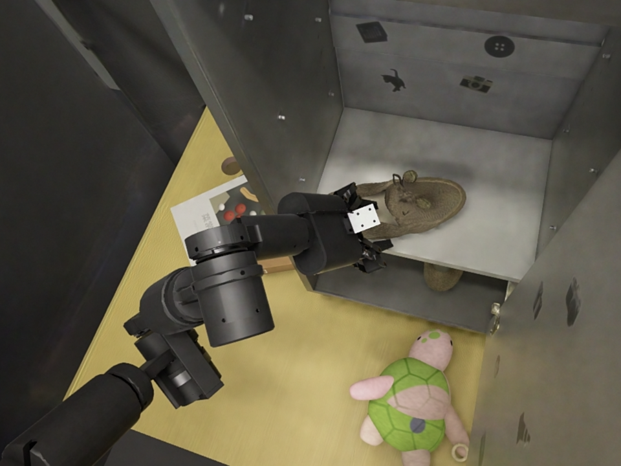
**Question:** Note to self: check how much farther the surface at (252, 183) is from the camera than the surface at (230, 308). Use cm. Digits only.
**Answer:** 18.1

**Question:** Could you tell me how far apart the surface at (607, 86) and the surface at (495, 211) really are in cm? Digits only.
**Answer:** 28.1

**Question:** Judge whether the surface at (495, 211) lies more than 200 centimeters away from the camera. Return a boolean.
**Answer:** false

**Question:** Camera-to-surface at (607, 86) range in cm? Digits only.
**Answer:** 57.6

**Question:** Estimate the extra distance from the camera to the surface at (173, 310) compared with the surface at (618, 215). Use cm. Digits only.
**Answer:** 17.4

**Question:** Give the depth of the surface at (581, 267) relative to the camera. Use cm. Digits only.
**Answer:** 43.1

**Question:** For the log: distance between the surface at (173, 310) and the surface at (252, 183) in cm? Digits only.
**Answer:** 17.8

